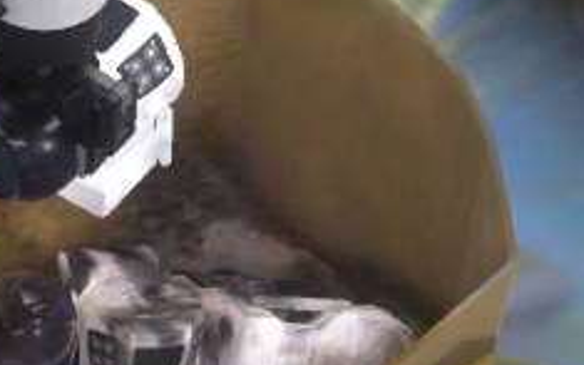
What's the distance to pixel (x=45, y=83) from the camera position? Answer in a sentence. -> Looking through the camera, pixel (x=45, y=83) is about 2.27 meters away.
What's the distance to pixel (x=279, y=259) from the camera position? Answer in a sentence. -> Looking through the camera, pixel (x=279, y=259) is about 3.09 meters away.
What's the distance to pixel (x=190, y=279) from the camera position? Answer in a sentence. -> Looking through the camera, pixel (x=190, y=279) is about 3.03 meters away.
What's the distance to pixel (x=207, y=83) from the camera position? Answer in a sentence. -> Looking through the camera, pixel (x=207, y=83) is about 2.93 meters away.
